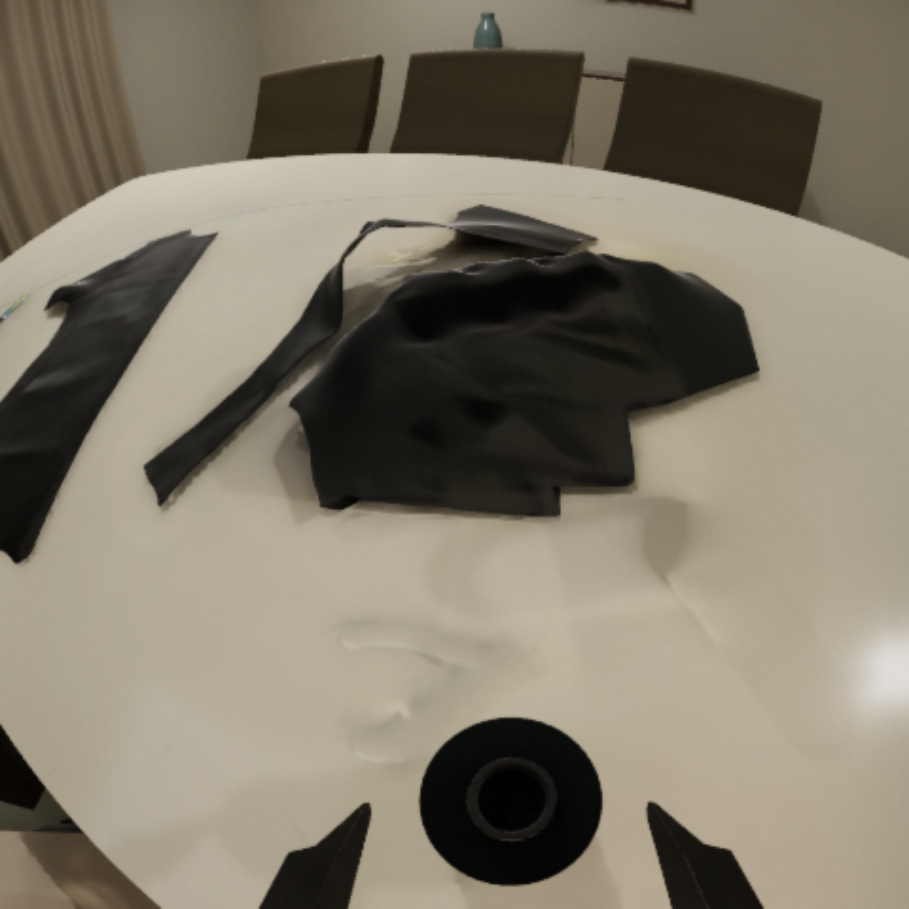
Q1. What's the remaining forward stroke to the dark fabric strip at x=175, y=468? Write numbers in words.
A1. One hundred ninety-five millimetres.

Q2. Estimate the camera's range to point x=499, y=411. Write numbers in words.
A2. Three hundred thirty-one millimetres.

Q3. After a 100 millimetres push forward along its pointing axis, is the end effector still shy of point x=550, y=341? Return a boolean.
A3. True

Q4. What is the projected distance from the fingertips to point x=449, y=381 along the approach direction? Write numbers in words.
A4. Two hundred twenty millimetres.

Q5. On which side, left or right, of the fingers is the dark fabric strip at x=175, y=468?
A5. Left.

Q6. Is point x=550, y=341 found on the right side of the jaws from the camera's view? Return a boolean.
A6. True

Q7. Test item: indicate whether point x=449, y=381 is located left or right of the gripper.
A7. Left.

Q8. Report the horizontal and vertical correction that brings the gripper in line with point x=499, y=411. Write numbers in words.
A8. Five millimetres left and one hundred thirty-two millimetres up.

